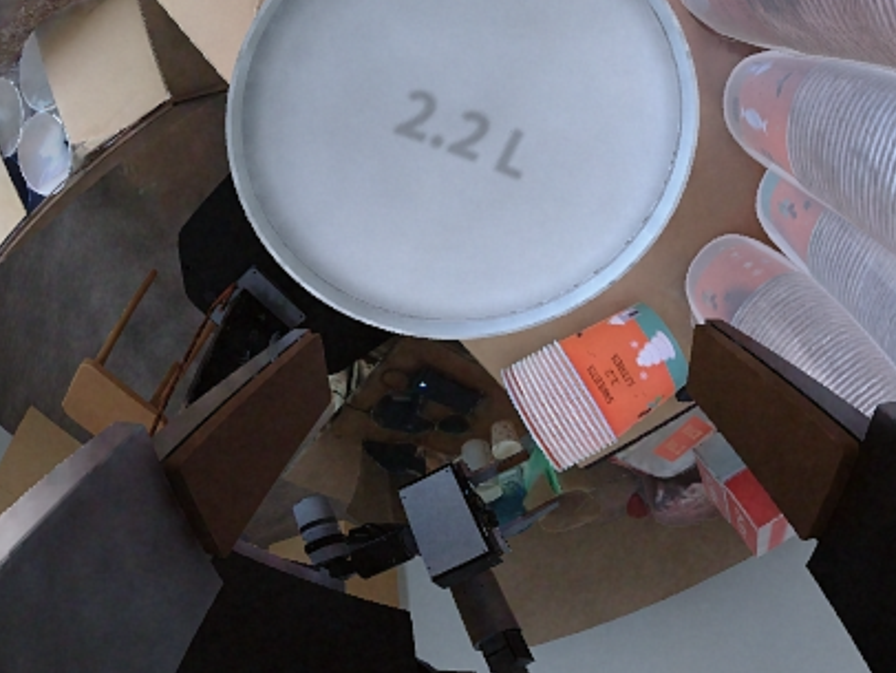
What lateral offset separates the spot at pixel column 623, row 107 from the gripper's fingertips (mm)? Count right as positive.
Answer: +34
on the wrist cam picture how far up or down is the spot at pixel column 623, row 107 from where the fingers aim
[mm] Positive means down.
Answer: -59
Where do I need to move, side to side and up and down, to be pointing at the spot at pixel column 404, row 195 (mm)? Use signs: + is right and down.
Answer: (-29, -32)
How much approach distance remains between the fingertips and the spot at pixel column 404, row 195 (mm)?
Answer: 49
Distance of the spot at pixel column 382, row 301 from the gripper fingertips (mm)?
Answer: 73
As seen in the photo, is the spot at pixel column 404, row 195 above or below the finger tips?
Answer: above
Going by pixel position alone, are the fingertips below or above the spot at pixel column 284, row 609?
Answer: above
